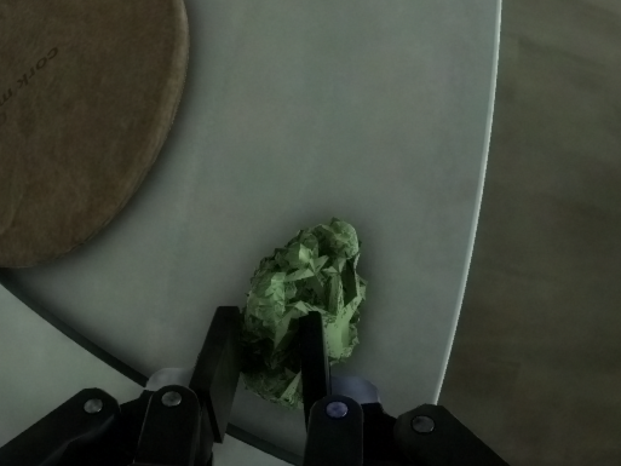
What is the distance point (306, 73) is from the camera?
17.0 cm

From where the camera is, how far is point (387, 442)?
88 millimetres

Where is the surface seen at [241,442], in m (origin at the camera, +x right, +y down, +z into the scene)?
(-0.026, 0.080, 0.152)

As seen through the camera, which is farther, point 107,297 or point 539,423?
point 539,423

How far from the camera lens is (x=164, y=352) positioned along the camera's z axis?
0.551ft

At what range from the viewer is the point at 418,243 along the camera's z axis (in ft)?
0.524

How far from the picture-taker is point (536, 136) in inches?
41.77

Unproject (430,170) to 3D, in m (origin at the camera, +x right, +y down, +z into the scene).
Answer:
(0.046, -0.024, 0.161)

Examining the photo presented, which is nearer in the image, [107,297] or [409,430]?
[409,430]

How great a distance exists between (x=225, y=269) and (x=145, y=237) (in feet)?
0.124

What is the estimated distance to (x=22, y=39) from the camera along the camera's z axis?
0.599 feet

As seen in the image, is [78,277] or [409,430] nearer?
[409,430]

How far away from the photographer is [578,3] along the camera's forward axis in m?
1.070

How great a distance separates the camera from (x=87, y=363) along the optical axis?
0.532 ft

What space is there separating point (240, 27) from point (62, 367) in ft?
0.556

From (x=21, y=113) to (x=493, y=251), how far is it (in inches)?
42.34

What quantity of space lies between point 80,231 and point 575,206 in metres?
1.193
